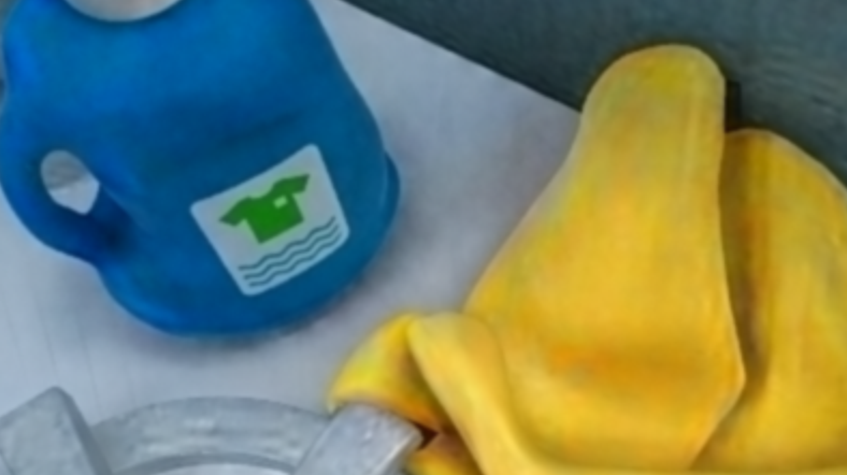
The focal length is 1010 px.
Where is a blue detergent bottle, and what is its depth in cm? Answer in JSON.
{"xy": [213, 220], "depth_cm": 19.8}
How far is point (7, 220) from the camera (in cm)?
26.7
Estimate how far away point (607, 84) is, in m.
0.233
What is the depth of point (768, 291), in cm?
21.9
